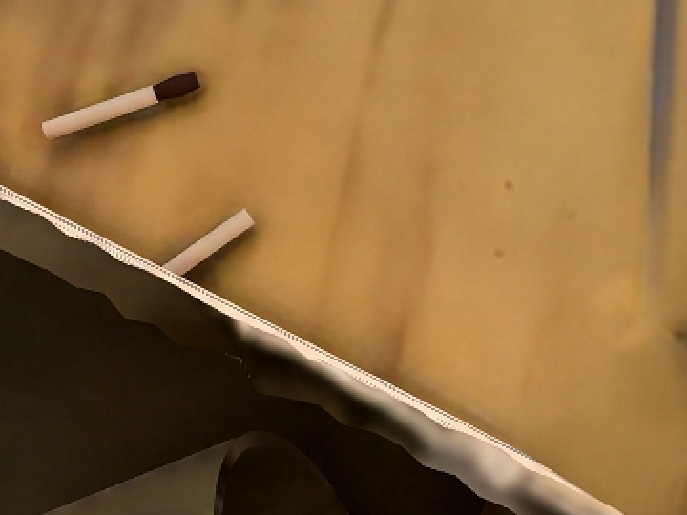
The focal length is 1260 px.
Looking at point column 277, row 86 and point column 474, row 483, the one further back is point column 277, row 86.
The camera is separated from point column 537, row 187 by 40.6 cm.
For point column 119, row 176 versus point column 92, row 287, the deeper object is point column 119, row 176.
Taking depth into account, point column 277, row 86 and point column 537, row 187 are 8.9 cm apart.
